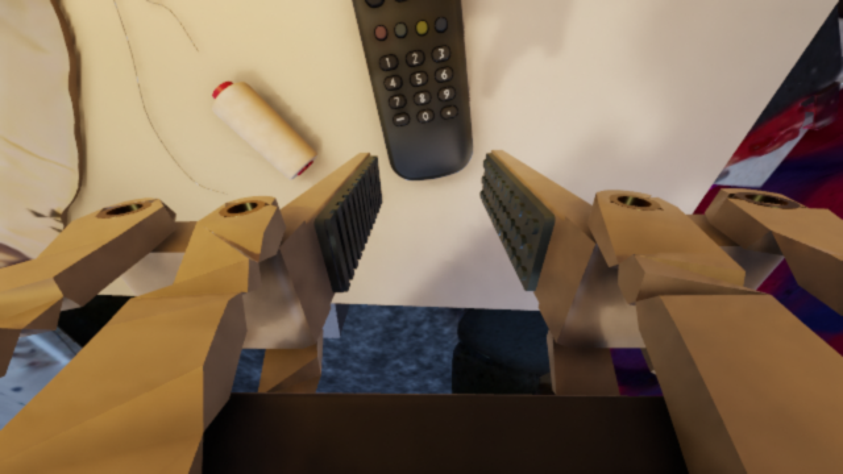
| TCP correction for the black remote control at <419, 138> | 0.6 cm to the left; 0.5 cm up |
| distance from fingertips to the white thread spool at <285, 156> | 10.2 cm |
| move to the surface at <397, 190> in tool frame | 2.4 cm to the left; 3.5 cm down; 8.2 cm forward |
